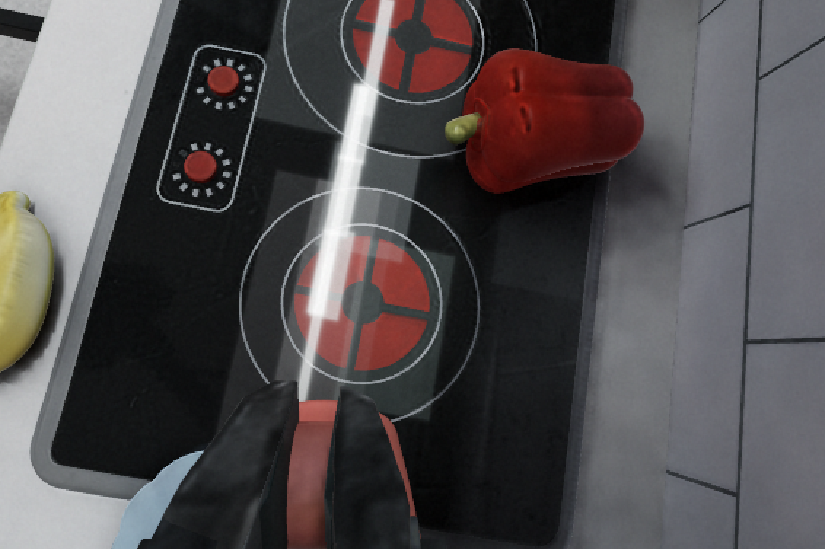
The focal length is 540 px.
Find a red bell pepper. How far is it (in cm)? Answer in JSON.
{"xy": [560, 123], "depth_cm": 17.5}
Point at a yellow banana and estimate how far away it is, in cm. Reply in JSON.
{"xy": [26, 241], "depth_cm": 18.1}
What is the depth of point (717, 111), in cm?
22.0
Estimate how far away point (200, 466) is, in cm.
9.3
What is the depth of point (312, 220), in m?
0.206
